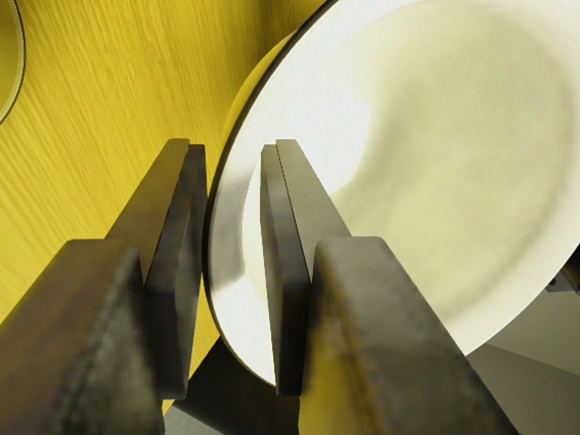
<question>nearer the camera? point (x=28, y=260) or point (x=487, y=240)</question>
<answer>Point (x=487, y=240).</answer>
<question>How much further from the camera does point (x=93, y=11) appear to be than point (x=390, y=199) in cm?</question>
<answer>9.8 centimetres.</answer>
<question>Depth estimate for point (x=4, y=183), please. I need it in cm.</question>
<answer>20.4 centimetres.</answer>
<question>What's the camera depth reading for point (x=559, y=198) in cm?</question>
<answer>10.0 centimetres.</answer>
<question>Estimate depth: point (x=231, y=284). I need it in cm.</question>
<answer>6.9 centimetres.</answer>
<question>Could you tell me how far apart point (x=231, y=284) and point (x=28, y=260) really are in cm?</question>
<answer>20.8 centimetres.</answer>
